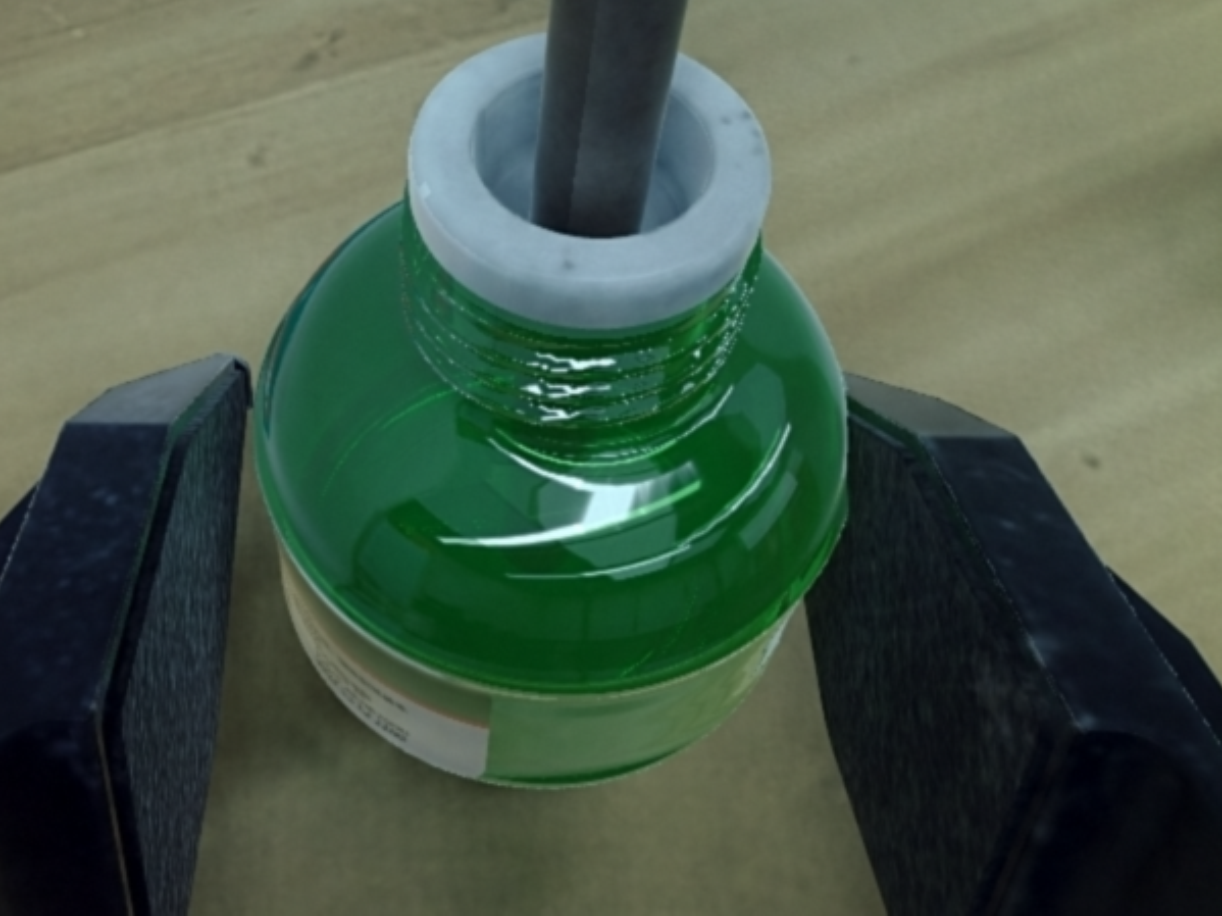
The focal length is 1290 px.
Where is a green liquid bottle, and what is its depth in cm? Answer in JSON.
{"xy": [541, 496], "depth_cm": 8.1}
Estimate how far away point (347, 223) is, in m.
0.147
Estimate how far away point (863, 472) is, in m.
0.089
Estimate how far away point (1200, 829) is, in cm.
6.0
